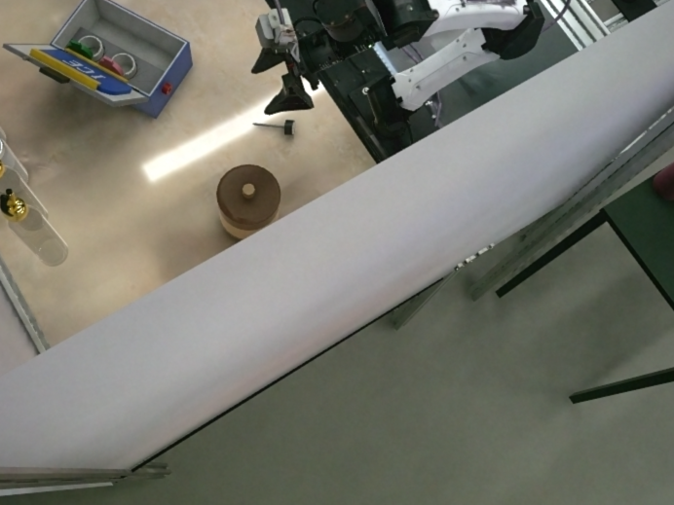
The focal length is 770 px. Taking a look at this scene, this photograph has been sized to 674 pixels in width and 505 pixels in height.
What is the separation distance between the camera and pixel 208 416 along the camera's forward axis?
53.81 inches

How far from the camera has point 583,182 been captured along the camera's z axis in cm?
147.5

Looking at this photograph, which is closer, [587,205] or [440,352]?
[587,205]

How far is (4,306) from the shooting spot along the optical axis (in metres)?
1.347

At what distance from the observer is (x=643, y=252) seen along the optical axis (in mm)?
1550

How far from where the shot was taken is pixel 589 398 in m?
2.099

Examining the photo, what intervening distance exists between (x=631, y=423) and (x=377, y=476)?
29.72 inches

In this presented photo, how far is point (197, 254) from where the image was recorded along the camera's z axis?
56.86 inches

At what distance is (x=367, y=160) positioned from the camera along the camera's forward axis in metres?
1.534

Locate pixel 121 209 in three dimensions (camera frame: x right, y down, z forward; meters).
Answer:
(-0.410, -0.081, 1.453)

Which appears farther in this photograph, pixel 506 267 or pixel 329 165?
pixel 506 267

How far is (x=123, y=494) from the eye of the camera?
2023mm

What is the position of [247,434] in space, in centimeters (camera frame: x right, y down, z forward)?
(-24.4, 49.8, 209.8)

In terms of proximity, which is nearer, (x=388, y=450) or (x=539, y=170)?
(x=539, y=170)

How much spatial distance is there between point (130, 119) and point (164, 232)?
0.803 ft

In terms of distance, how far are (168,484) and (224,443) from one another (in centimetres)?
18.0

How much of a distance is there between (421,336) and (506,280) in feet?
1.039
